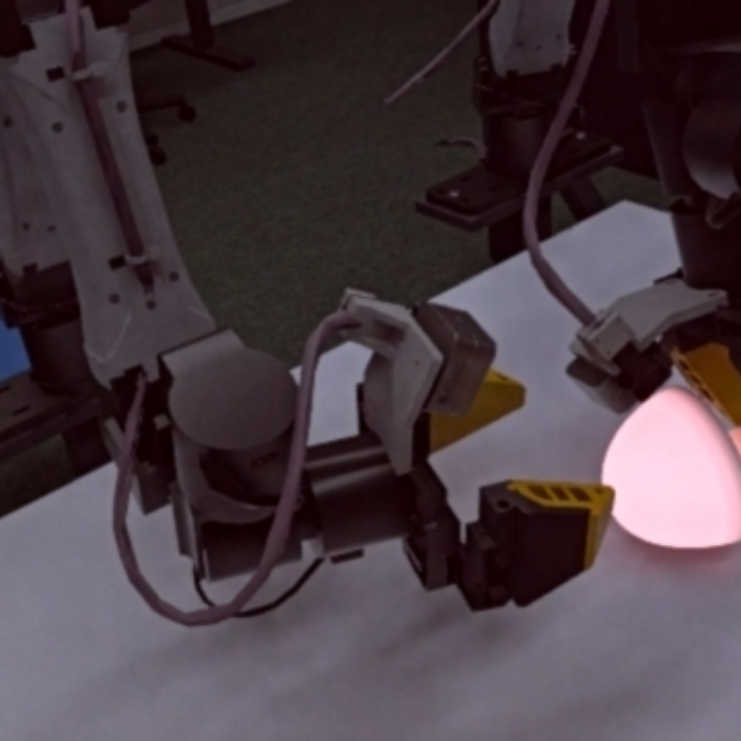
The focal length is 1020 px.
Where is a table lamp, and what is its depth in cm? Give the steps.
Pixel: (680, 437)
Edges: (656, 543), (716, 415)
Apparent size = √((716 - 656)² + (543 - 415)²) = 141 px
True size ≈ 7.8 cm
Distance = focal length × true size / apparent size = 1020 × 7.8 / 141 = 56.4 cm
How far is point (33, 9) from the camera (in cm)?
51.9
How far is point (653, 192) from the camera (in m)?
2.368
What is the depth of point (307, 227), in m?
2.512
